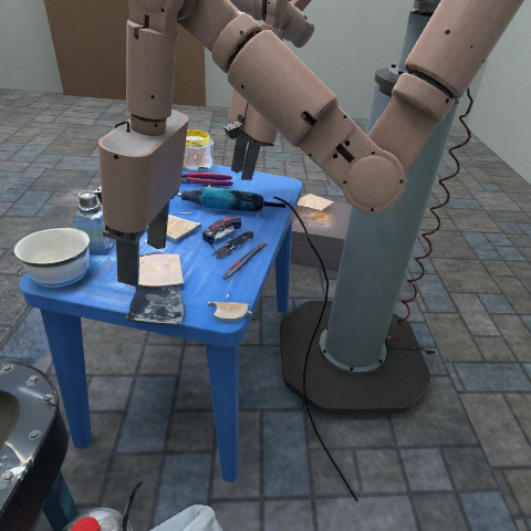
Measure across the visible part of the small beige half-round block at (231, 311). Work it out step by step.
Actual size ≈ 6.0 cm
Endpoints: (215, 311), (250, 311)
Size in pixels = 250 - 215 = 35 px
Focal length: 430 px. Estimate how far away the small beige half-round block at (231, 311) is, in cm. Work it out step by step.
Distance from the camera = focal length · actual size / size in pixels = 430 · 6.0 / 35 = 73.7 cm
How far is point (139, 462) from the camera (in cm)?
103.2
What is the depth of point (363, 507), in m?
1.006
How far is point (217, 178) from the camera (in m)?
1.181
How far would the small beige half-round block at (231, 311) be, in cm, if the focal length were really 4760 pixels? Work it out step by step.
Distance from the camera = focal length · actual size / size in pixels = 4760 · 6.0 / 35 = 816.0 cm
